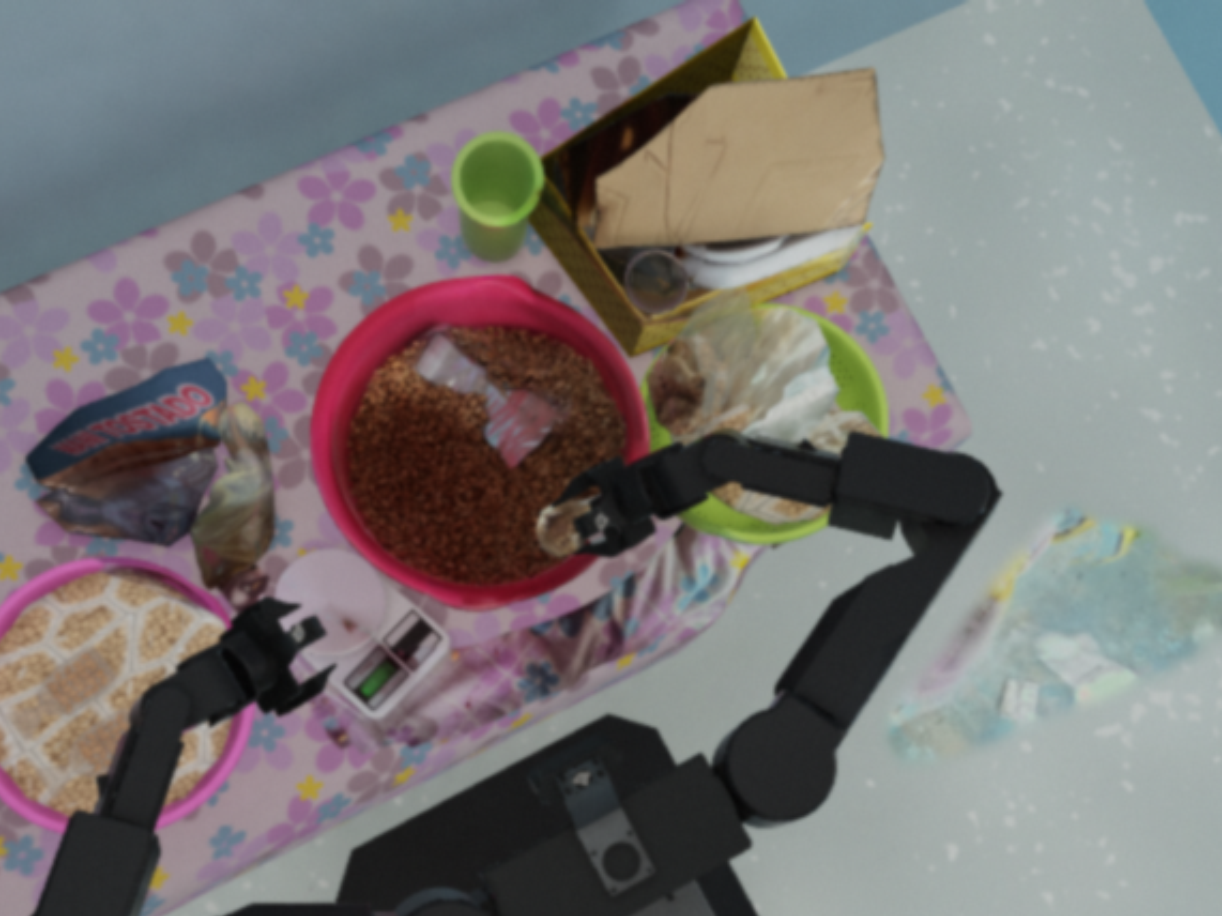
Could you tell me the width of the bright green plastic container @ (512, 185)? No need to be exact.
0.1 meters

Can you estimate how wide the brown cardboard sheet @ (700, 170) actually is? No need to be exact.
0.2 meters

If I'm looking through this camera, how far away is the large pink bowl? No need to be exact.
2.2 meters

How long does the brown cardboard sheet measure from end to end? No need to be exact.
0.4 meters

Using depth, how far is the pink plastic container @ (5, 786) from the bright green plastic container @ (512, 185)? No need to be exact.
1.0 meters

